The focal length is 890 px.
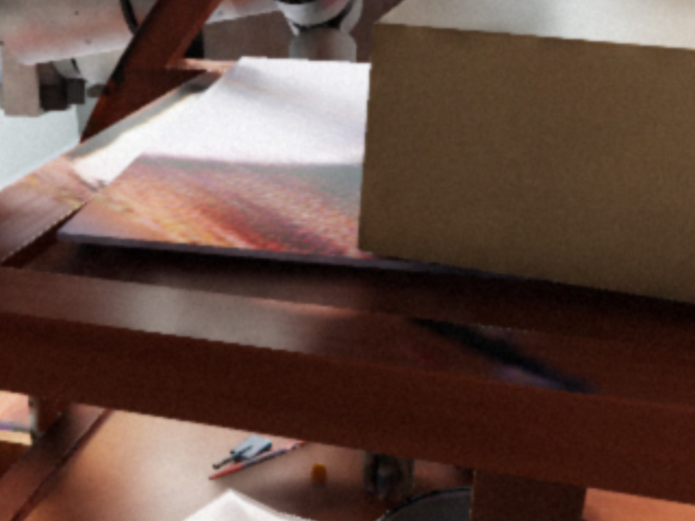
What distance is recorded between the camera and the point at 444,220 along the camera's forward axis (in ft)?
0.90

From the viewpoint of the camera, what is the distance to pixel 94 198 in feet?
1.07

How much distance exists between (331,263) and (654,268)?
0.10m

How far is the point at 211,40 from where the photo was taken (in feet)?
3.06

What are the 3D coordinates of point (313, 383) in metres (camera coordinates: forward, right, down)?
(0.229, -0.009, 0.032)

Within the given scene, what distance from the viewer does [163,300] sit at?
0.833ft

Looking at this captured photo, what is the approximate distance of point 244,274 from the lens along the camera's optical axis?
28.7 cm

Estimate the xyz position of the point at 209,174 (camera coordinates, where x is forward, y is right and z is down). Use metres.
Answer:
(0.353, -0.056, -0.033)

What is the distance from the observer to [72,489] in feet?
1.82

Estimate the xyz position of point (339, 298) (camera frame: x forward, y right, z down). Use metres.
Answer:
(0.272, -0.003, 0.012)

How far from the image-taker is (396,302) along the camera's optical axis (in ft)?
0.89

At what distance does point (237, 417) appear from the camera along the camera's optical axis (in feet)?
0.79

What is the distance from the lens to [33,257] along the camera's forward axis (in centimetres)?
29.5

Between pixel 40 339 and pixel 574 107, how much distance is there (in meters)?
0.16
